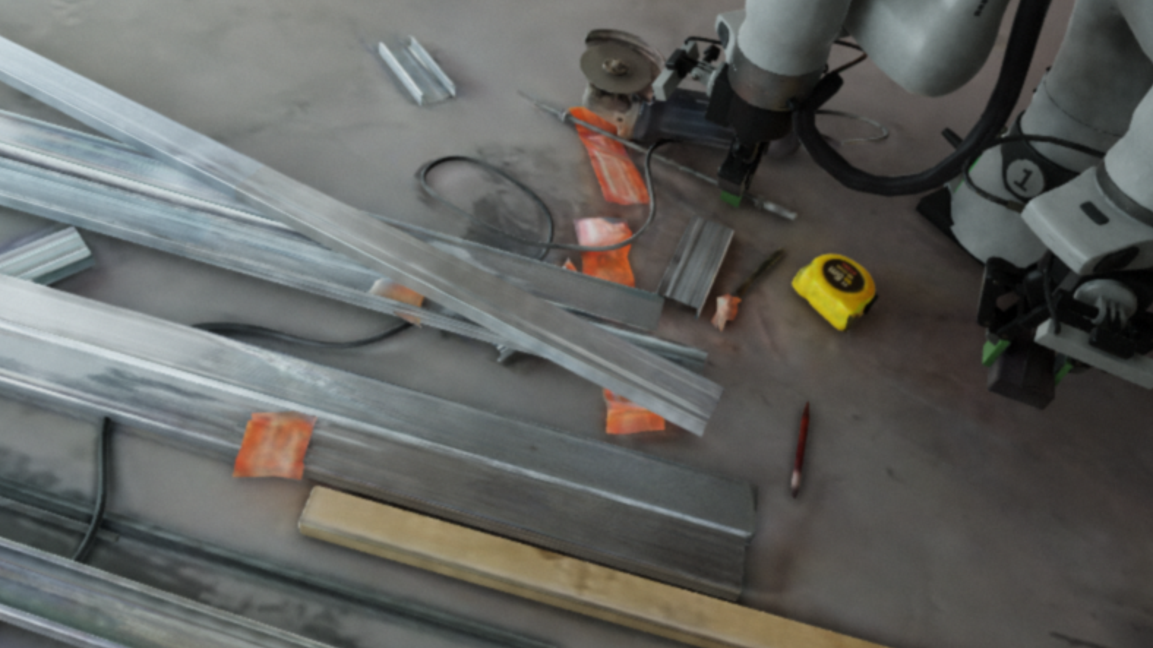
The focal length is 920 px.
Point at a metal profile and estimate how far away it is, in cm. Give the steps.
Pixel: (144, 400)
Opposite edges: (16, 393), (32, 336)
Size in the image = √((32 - 16)² + (393 - 336)²) = 59 px
Real size ≈ 5.1 cm
Depth = focal length × real size / size in the image = 920 × 5.1 / 59 = 79.5 cm
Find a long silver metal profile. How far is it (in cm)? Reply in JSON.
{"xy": [208, 246], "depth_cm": 92.4}
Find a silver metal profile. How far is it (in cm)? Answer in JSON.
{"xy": [275, 198], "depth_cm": 92.6}
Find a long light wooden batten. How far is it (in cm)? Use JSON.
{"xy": [656, 606], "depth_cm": 70.6}
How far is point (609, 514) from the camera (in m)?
0.757
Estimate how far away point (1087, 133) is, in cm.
89.1
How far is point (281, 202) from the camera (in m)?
0.922
